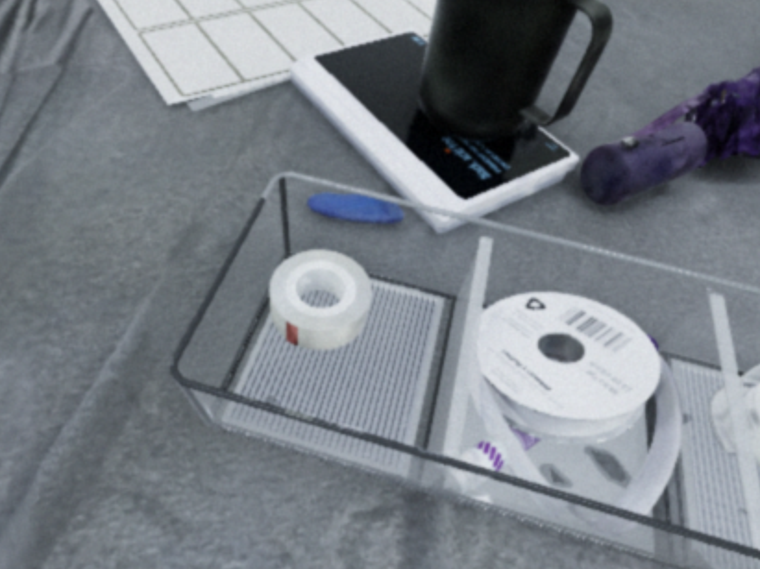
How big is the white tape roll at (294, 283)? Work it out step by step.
Real span ≈ 5.1 cm
Edges: (270, 299), (371, 299)
Span in the image = 371 - 270 = 101 px
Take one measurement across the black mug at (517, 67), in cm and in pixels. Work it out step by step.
Real span ≈ 10.1 cm
Edges: (422, 67), (595, 67)
Span in the image = 595 - 422 = 173 px
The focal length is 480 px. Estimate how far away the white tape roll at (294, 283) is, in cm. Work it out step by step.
Distance from the camera = focal length * real span / span in the image = 480 * 5.1 / 101 = 24.2 cm
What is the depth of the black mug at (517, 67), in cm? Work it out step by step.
Distance from the camera = focal length * real span / span in the image = 480 * 10.1 / 173 = 28.0 cm
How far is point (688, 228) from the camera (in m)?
0.326
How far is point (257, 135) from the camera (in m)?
0.339
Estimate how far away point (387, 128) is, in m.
0.335
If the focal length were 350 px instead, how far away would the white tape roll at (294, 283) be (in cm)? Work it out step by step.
Distance from the camera = focal length * real span / span in the image = 350 * 5.1 / 101 = 17.7 cm
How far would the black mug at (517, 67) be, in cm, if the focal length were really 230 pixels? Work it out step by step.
Distance from the camera = focal length * real span / span in the image = 230 * 10.1 / 173 = 13.4 cm
